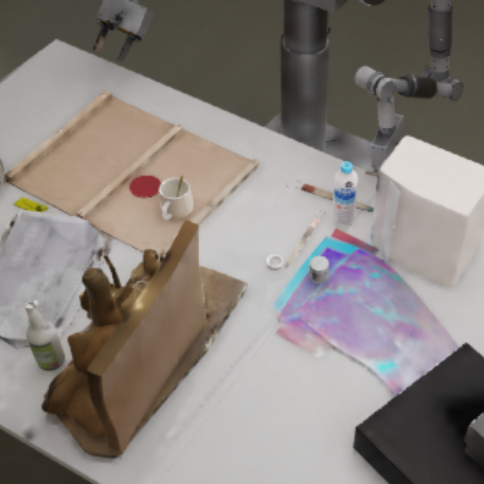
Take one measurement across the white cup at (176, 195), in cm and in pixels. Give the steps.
Real size ≈ 11.2 cm
Edges: (176, 178), (176, 218)
Apparent size = 218 - 178 = 40 px
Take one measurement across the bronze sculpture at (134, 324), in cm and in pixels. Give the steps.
Real size ≈ 50.1 cm
Edges: (58, 417), (198, 248)
Apparent size = √((198 - 58)² + (417 - 248)²) = 219 px
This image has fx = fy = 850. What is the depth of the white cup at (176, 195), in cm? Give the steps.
Depth = focal length × real size / apparent size = 850 × 11.2 / 40 = 238.0 cm
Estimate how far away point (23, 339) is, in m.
2.032
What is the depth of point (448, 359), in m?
1.988
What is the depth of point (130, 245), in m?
2.257
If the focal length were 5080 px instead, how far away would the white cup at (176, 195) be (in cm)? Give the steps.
Depth = focal length × real size / apparent size = 5080 × 11.2 / 40 = 1422.4 cm
